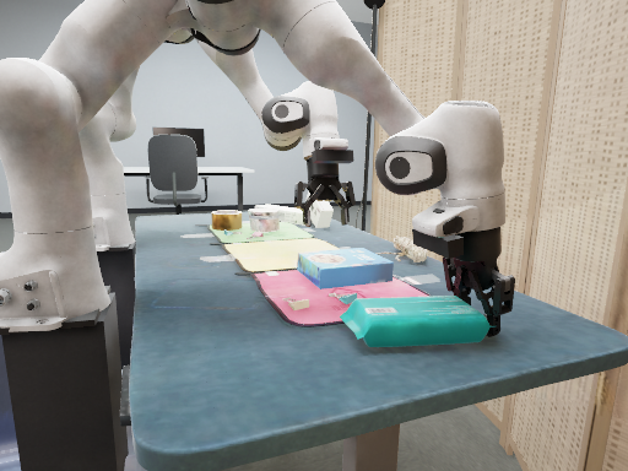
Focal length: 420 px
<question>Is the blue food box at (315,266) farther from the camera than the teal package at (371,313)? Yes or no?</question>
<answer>Yes.</answer>
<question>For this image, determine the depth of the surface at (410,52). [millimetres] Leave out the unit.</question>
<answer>1848</answer>
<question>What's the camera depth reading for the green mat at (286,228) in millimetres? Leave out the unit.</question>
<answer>1429</answer>
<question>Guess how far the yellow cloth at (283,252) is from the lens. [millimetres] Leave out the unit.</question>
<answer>1113</answer>
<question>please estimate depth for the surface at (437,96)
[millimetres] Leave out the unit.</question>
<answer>1767</answer>
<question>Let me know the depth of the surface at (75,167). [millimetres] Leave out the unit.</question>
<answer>644</answer>
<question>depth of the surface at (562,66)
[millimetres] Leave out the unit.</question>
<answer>1168</answer>
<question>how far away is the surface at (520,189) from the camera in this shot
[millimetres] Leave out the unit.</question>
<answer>1368</answer>
